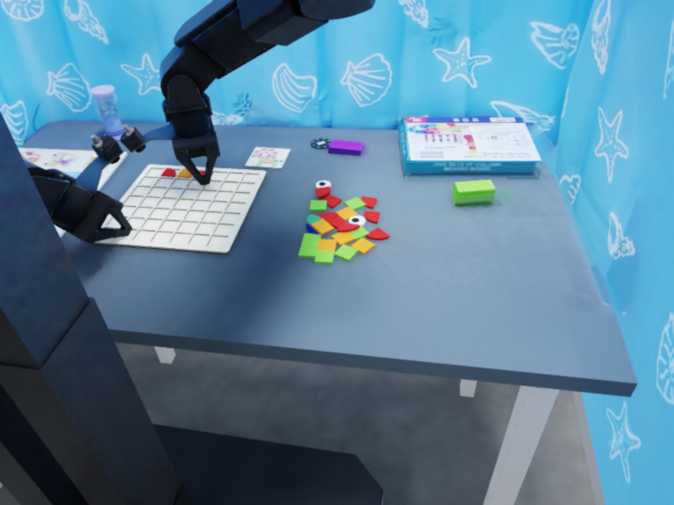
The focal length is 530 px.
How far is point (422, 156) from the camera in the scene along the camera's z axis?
89.8 centimetres

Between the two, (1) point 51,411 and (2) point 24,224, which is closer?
(2) point 24,224

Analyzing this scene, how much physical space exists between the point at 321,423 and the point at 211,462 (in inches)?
15.54

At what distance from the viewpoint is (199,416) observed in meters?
1.411

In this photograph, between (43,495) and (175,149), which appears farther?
(175,149)

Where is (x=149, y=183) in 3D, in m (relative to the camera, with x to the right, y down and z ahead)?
(-0.320, -0.118, 0.911)

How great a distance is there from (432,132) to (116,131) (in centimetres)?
60.2

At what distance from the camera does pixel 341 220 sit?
31.89 inches

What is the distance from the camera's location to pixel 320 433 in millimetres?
1362

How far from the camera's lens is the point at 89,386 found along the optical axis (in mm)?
450

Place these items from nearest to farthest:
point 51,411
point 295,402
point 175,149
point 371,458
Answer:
point 51,411 → point 175,149 → point 371,458 → point 295,402

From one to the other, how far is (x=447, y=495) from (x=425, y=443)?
0.137m

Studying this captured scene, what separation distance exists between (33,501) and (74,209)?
0.342 meters

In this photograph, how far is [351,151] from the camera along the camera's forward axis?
0.960m

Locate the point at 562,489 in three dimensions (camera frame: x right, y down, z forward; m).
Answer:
(0.521, 0.548, 1.232)

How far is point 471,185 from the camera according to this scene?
32.64 inches

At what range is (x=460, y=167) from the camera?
34.80 inches
